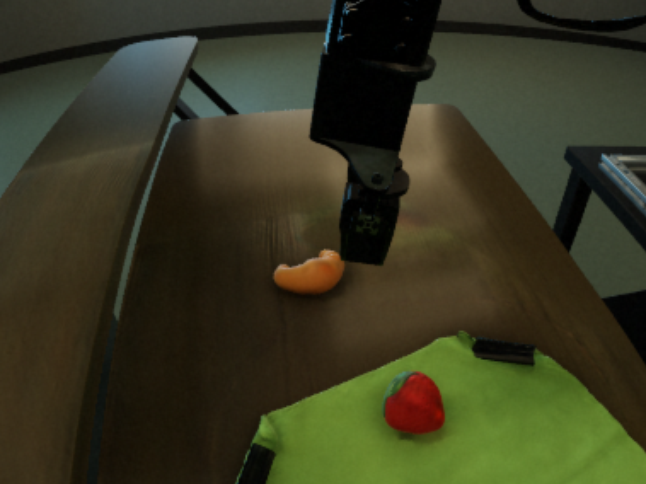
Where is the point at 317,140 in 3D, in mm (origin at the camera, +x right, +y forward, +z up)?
(-3, 243, 51)

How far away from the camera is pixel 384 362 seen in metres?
0.37

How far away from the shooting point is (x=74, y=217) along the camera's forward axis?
30.7 cm

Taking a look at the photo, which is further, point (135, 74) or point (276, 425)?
point (135, 74)

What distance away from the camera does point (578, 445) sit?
29.4 cm

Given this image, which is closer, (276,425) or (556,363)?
(276,425)

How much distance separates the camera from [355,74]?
0.714 feet

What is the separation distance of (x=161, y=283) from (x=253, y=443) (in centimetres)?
19.4

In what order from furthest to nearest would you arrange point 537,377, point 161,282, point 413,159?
point 413,159, point 161,282, point 537,377

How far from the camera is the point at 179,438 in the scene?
32.0cm

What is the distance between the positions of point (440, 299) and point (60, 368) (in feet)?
1.02

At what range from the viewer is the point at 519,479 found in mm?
280

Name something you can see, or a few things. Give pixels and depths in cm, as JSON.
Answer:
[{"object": "red strawberry", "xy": [406, 396], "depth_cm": 30.0}, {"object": "orange croissant", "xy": [328, 270], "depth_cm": 41.7}]

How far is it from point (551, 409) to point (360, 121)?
0.826ft

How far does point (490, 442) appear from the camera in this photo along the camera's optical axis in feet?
1.00

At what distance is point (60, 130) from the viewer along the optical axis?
41.6 cm

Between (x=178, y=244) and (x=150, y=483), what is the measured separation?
0.818 ft

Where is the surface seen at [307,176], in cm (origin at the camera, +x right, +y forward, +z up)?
(-1.9, 57.6, 7.7)
